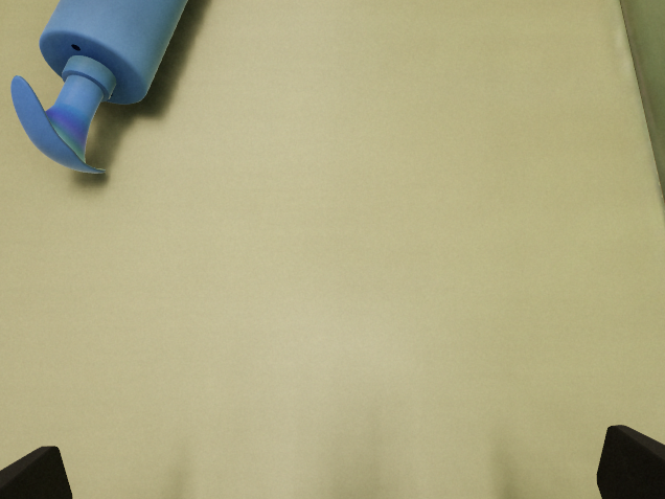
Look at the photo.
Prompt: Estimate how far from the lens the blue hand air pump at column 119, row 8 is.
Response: 211 mm

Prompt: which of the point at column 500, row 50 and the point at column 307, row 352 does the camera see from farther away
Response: The point at column 500, row 50

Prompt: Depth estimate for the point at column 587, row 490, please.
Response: 191 mm

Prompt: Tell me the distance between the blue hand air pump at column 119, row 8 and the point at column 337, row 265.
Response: 122 mm

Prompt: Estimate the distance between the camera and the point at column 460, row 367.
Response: 206 mm

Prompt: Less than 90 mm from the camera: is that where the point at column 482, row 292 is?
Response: No

